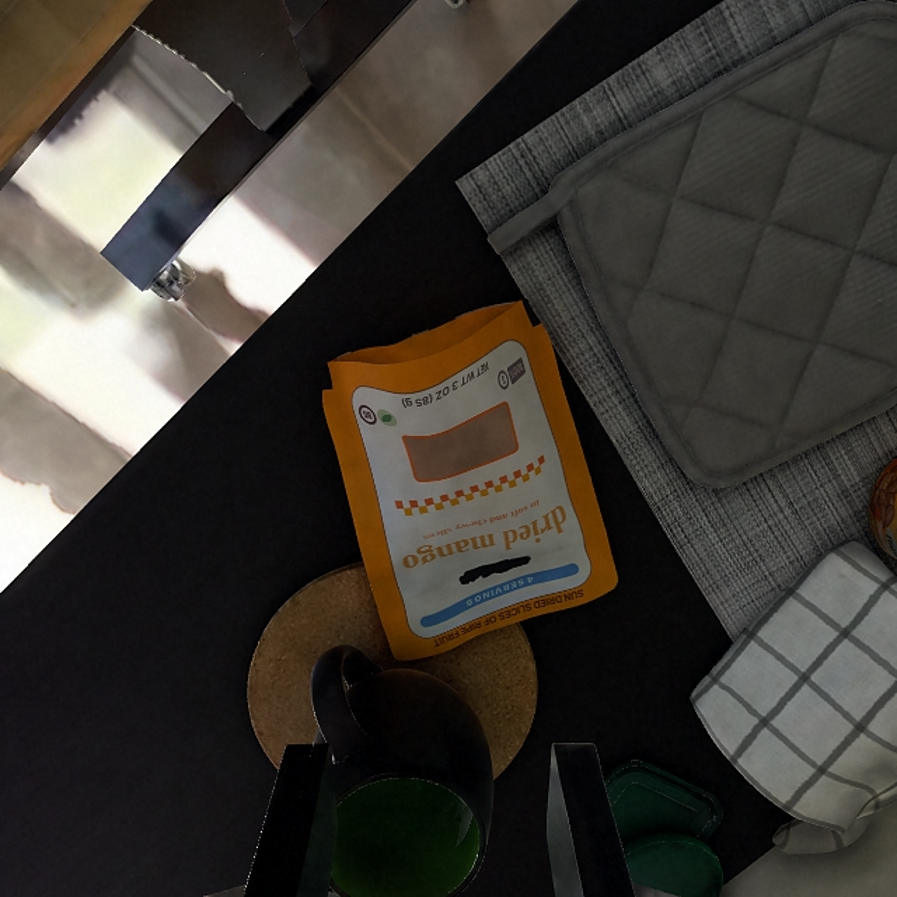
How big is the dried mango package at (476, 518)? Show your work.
Actual size: about 18.4 cm
Edge pixels: (422, 332), (507, 624)
Apparent size = sqrt((507 - 422)^2 + (624 - 332)^2) = 304 px
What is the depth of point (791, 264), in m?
0.426
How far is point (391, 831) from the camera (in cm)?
46.2
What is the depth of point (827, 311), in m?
0.437
